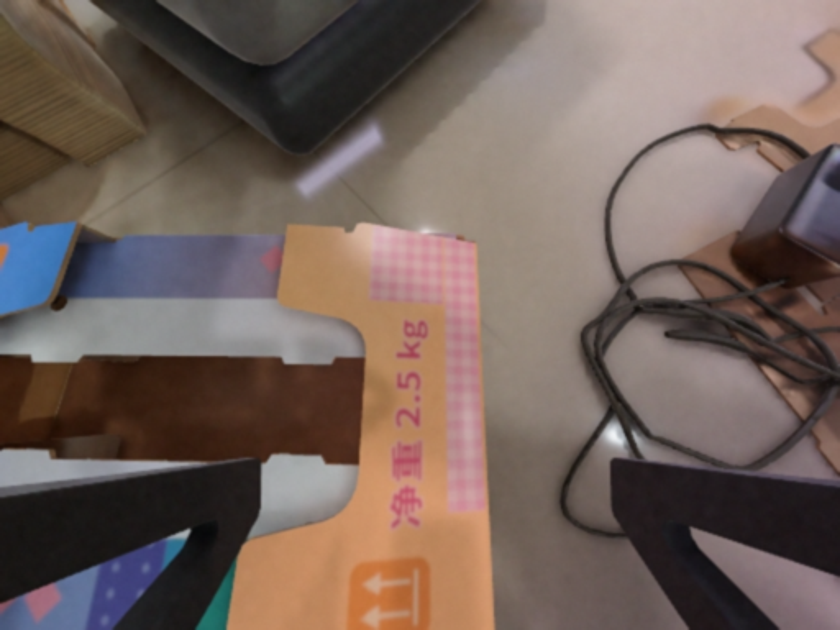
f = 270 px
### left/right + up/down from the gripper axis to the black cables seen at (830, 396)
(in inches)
You'd move 14.3 inches right and 0.9 inches down.

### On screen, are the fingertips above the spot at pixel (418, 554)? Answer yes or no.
Yes.

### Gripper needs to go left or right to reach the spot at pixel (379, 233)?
Left!

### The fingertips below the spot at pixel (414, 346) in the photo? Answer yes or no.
Yes.

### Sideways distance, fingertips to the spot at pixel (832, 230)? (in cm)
It comes to 36.4 centimetres right.

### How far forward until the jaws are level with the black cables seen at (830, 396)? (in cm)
17.0 centimetres from the fingertips.

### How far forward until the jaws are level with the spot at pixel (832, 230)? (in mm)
165 millimetres forward.

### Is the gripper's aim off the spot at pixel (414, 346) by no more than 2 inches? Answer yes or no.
yes

